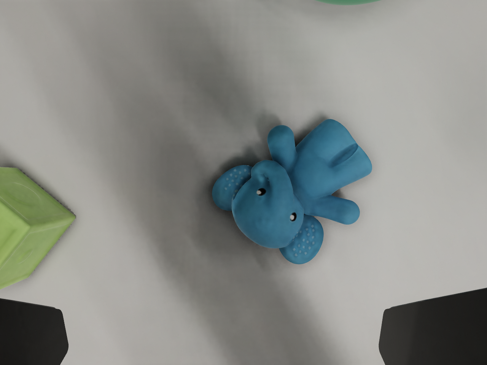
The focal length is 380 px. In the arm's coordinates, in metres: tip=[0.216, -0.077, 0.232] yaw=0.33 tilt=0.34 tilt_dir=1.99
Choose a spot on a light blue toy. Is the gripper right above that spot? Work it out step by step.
Light blue toy: pixel (261, 197)
Spot straight below the gripper: (244, 231)
Offset right in the picture ≈ 0.011 m
Offset up in the picture ≈ 0.025 m
Picture right, in the arm's axes = (cos(yaw), sin(yaw)) = (cos(0.33), sin(0.33)) = (0.946, 0.324)
Picture up, in the arm's axes = (-sin(yaw), cos(yaw)) = (-0.324, 0.946)
Move = offset right × picture right + offset up × picture up = 0.011 × (0.946, 0.324) + 0.025 × (-0.324, 0.946) = (0.002, 0.027) m
Goal = tip + move = (0.216, -0.077) + (0.002, 0.027) = (0.218, -0.050) m
Length of the move = √(0.002² + 0.027²) = 0.027 m
Lined up (within 0.02 m)? 0.027 ≥ 0.02, so no
